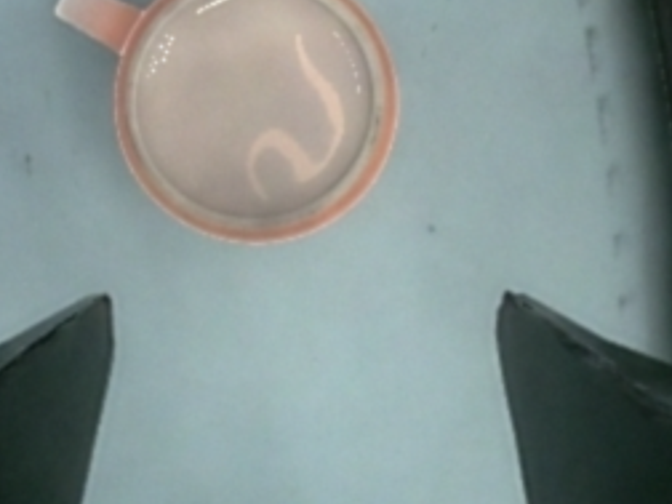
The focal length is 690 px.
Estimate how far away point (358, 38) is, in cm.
18.5
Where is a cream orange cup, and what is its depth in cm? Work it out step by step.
Position in the image: (270, 89)
Endpoints: (120, 142), (370, 21)
Size in pixels = √((370 - 120)² + (142 - 21)²) = 278 px
Real size ≈ 7.7 cm
Distance from the camera = focal length · real size / size in pixels = 690 · 7.7 / 278 = 19.1 cm
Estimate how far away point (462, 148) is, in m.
0.277
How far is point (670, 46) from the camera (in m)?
0.246
